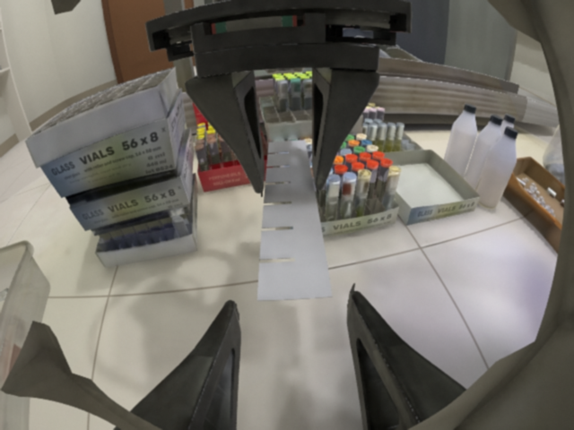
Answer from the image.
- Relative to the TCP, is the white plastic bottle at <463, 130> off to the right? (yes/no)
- Yes
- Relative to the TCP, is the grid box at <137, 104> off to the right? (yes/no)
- No
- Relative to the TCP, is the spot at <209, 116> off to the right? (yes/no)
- No
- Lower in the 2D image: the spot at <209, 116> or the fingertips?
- The fingertips
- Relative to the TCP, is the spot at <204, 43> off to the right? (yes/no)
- No
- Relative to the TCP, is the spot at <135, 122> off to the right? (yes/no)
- No
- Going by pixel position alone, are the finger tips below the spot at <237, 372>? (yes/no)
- No
